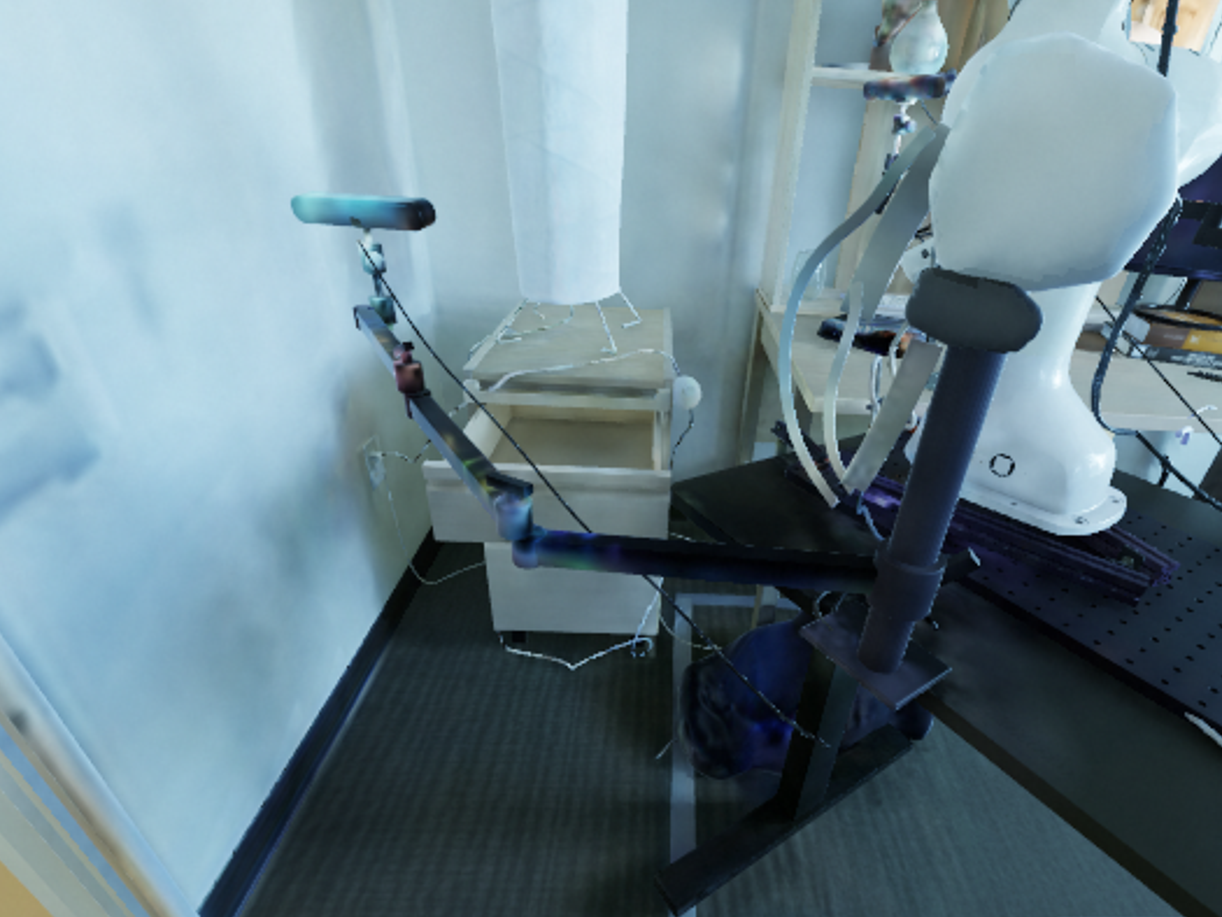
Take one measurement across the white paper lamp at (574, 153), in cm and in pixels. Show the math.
Actual span ≈ 22.3 cm
Edges: (505, 155), (623, 152)
Span in the image = √((623 - 505)² + (155 - 152)²) = 118 px
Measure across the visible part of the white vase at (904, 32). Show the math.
Actual span ≈ 13.1 cm
Edges: (878, 32), (944, 32)
Span in the image = 944 - 878 = 66 px
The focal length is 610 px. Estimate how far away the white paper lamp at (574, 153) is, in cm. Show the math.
Depth = focal length × actual span / span in the image = 610 × 22.3 / 118 = 115.3 cm
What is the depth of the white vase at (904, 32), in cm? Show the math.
Depth = focal length × actual span / span in the image = 610 × 13.1 / 66 = 121.1 cm
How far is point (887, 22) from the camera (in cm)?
126.0
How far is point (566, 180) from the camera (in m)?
1.099
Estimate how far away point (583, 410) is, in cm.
143.2
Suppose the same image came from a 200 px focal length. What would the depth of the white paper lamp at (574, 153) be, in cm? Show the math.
Depth = focal length × actual span / span in the image = 200 × 22.3 / 118 = 37.8 cm
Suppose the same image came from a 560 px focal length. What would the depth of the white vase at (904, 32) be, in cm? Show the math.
Depth = focal length × actual span / span in the image = 560 × 13.1 / 66 = 111.2 cm
